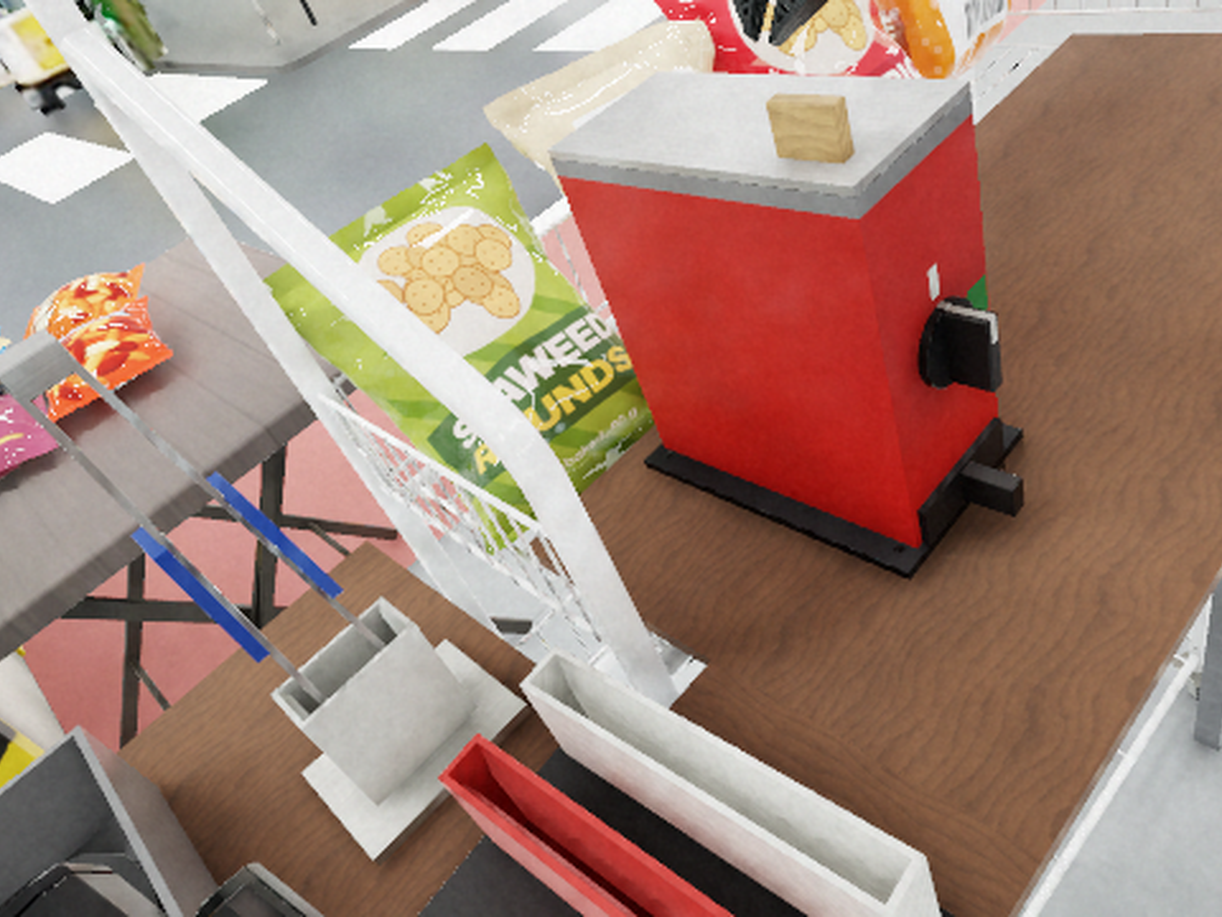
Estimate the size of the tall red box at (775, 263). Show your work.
True size ≈ 21.4 cm
Edges: (754, 74), (807, 537)
Size in pixels = √((807 − 754)² + (537 − 74)²) = 466 px
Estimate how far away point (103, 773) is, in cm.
40.6
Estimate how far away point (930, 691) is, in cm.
37.9
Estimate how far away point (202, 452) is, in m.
1.09
